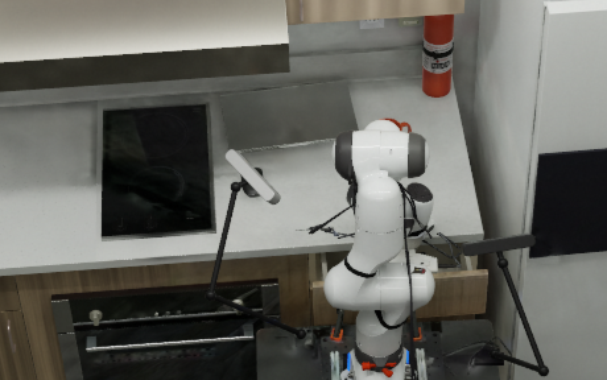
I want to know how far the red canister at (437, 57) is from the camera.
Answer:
475 centimeters.
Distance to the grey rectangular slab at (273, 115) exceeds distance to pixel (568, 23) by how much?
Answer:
97 centimeters.
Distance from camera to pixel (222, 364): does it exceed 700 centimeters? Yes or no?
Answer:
No.
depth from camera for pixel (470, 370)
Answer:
435 centimeters.
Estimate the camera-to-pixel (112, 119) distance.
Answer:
482 centimeters.
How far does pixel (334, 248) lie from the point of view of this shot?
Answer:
449 centimeters.
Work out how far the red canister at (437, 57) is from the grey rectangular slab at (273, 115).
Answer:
48 centimeters.
